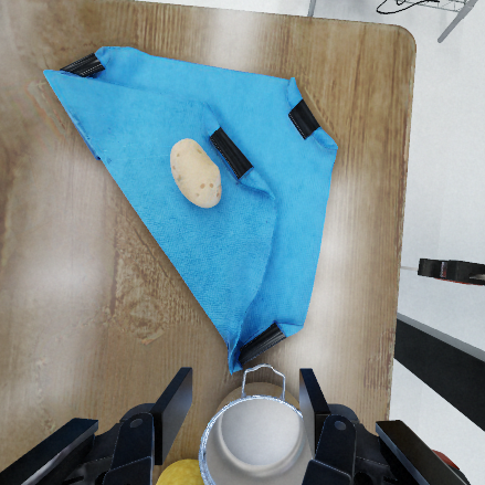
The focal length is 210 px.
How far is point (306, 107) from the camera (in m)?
0.21
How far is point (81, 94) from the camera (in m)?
0.20
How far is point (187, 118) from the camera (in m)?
0.21
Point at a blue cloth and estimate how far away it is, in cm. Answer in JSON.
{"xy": [132, 96], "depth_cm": 20.6}
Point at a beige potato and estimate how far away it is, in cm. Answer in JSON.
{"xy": [207, 193], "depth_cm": 17.5}
